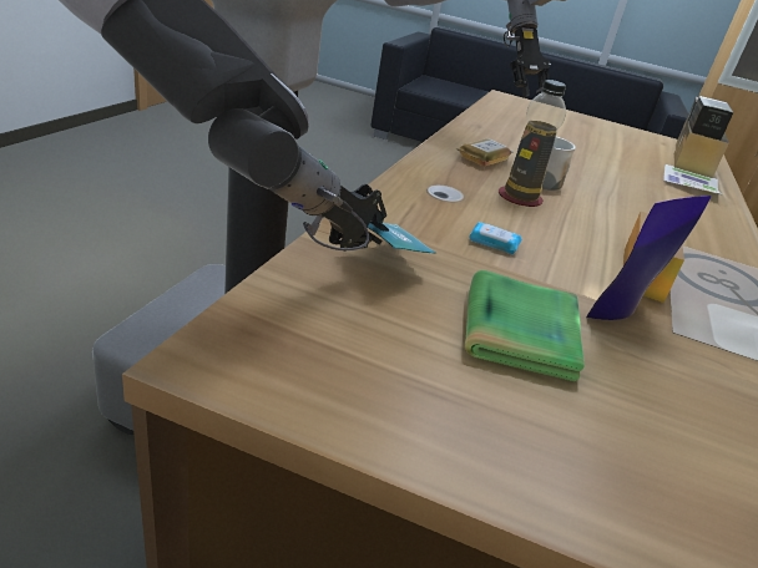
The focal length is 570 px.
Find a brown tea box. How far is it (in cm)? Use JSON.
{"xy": [703, 147], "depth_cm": 149.4}
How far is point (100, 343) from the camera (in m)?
1.318
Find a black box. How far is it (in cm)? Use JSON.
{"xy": [716, 112], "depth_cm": 145.5}
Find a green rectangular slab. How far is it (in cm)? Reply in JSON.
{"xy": [509, 336], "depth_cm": 69.0}
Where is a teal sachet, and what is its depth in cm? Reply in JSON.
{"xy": [404, 238], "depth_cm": 80.8}
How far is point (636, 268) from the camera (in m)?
0.769
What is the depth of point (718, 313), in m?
0.890
